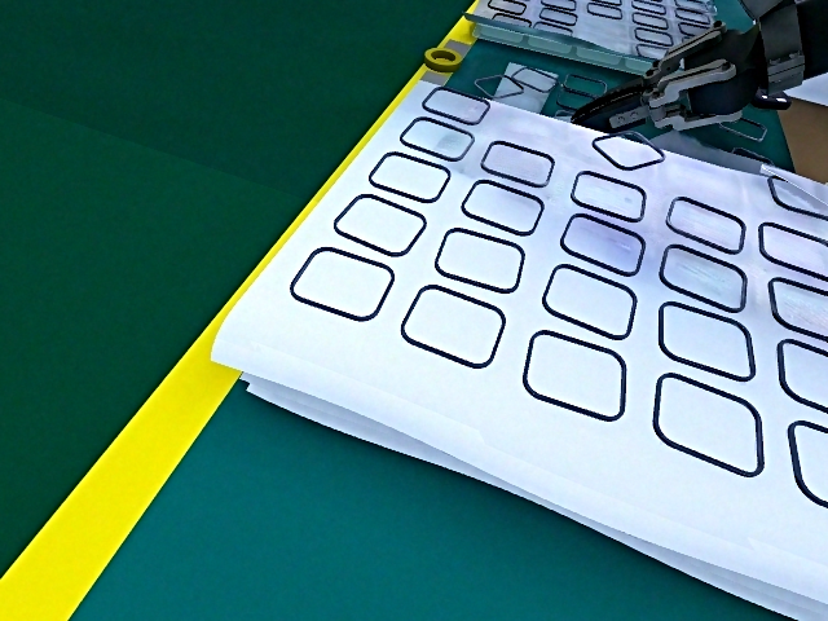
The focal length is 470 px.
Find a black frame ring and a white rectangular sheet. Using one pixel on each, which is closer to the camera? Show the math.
Black frame ring: pixel (624, 378), depth ~ 20.3 cm
White rectangular sheet: pixel (595, 34), depth ~ 53.5 cm
Compare the depths: 20.3 < 53.5
Closer to the camera: black frame ring
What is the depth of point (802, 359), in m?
0.22
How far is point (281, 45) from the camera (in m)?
0.48
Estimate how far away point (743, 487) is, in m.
0.18
